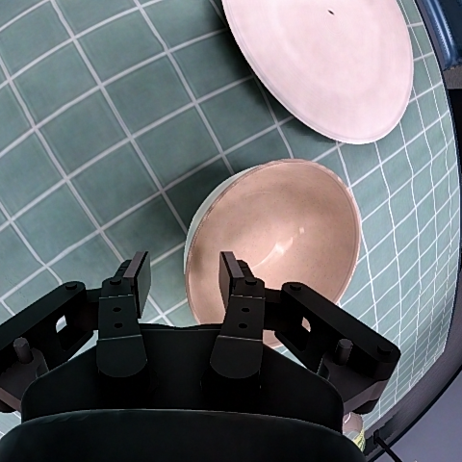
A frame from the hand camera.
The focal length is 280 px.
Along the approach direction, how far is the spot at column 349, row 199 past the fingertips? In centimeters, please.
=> 0.6 centimeters in the pointing direction.
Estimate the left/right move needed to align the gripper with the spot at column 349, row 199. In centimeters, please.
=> 9.9 centimeters to the right, approximately.
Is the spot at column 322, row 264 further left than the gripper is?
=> Nope.
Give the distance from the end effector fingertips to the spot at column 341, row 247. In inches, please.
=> That's about 4.3 inches.
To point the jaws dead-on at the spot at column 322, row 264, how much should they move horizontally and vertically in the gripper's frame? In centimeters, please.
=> You'd move 9.9 centimeters to the right and 1.2 centimeters down.
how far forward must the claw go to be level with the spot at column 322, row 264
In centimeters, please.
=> Roughly 3.0 centimeters ahead of the tips.
